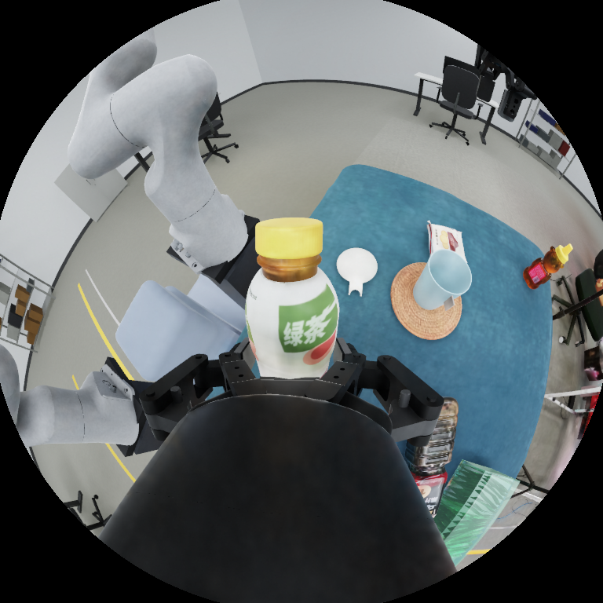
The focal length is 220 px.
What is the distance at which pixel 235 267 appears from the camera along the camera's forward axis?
0.45 metres

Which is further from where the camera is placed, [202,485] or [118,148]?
[118,148]

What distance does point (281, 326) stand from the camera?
0.12 metres

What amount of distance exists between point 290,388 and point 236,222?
401 mm

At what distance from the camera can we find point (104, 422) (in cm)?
24.7

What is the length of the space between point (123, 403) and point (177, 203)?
0.42m

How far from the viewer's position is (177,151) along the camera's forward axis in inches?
8.14

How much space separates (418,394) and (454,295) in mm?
249

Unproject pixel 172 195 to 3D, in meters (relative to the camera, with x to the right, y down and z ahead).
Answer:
(-0.198, -0.162, 0.261)

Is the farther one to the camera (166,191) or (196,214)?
(196,214)

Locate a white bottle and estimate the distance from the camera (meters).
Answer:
(278, 321), 0.120 meters

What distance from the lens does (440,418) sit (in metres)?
0.23

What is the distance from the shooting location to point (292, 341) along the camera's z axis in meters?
0.12

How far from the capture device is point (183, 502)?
1.6cm

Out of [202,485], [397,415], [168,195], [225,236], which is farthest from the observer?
[225,236]

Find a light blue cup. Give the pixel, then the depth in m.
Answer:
[447,264], 0.302 m

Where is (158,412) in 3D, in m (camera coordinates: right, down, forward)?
(-0.064, 0.049, 0.072)

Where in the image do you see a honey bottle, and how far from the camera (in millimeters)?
(535, 276), 292 millimeters

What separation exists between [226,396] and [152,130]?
0.994 feet

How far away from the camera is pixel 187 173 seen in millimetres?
250
